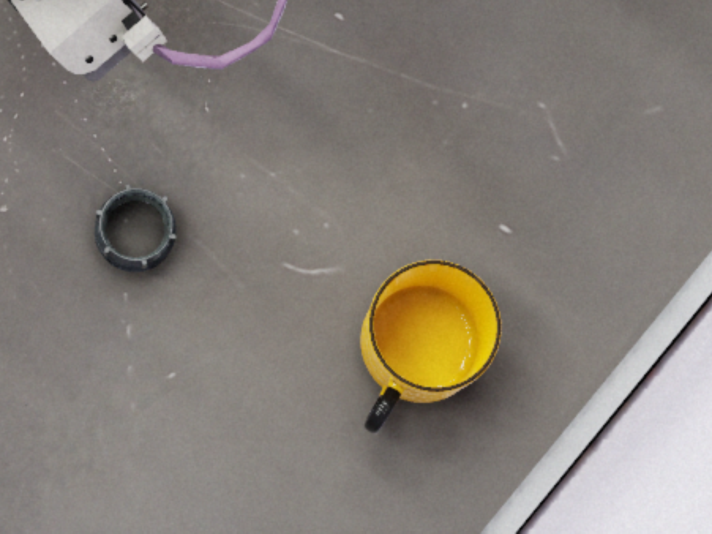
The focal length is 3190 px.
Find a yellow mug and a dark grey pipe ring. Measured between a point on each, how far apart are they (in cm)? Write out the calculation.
Yellow mug: pixel (441, 346), depth ≈ 220.9 cm
Dark grey pipe ring: pixel (169, 218), depth ≈ 219.4 cm
Gap across the image ≈ 20.8 cm
Depth gap = 220.9 − 219.4 = 1.5 cm
Total distance = √(gap across the image² + depth gap²) = √(20.8² + 1.5²) = 20.9 cm
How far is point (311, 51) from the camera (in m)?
2.256
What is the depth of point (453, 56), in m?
2.260
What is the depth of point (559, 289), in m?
2.227
